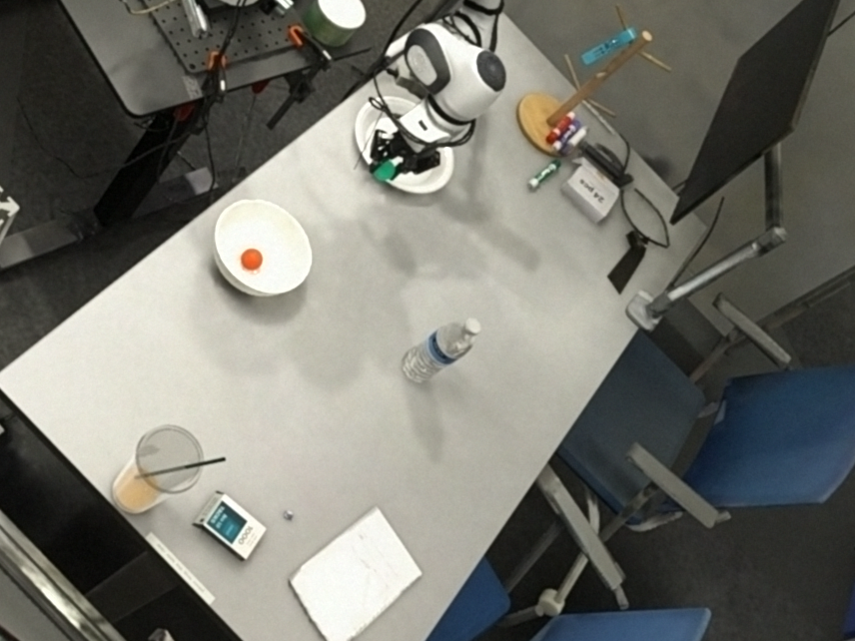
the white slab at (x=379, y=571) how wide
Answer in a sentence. That'd be about 14 cm.
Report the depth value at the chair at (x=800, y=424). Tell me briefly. Depth: 268 cm.
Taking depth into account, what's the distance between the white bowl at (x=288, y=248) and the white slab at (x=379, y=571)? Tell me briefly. roughly 57 cm
